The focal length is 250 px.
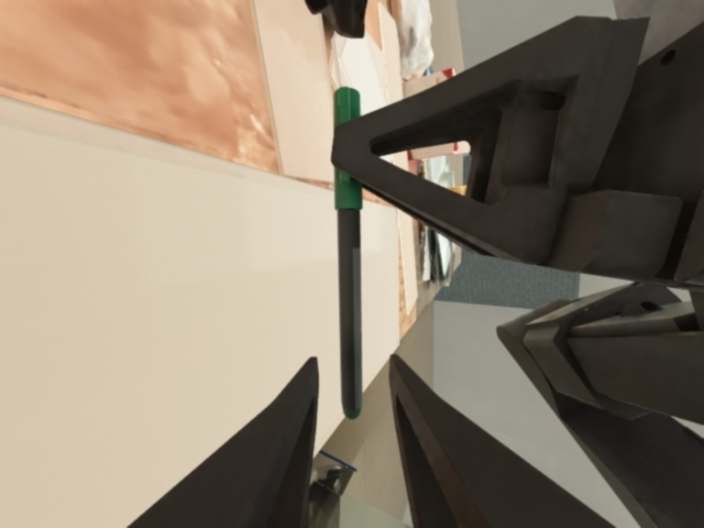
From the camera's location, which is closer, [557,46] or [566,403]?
[557,46]

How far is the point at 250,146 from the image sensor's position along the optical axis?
16.4 centimetres

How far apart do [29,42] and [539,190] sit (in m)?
0.171

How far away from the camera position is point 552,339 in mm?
225

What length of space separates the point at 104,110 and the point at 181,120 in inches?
1.20

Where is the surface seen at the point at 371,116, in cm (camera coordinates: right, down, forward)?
(0.7, -5.3, 9.0)

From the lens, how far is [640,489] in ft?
0.734

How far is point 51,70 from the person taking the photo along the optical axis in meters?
0.088

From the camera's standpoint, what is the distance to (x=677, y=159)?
63 mm

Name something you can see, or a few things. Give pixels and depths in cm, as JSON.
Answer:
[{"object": "marker pen", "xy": [350, 289], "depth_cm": 10.5}, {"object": "green pen cap", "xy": [344, 187], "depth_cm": 10.0}]

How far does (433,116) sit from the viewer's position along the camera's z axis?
0.084m

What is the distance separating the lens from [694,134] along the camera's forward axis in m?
0.061

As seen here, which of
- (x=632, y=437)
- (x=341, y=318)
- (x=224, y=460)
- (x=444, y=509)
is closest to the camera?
(x=224, y=460)

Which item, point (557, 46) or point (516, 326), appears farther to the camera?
point (516, 326)

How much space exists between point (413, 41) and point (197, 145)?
1.422 ft

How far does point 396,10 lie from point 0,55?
0.465 metres

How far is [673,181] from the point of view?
0.209 feet

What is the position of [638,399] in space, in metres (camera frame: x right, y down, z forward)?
(0.184, 0.087, 0.160)
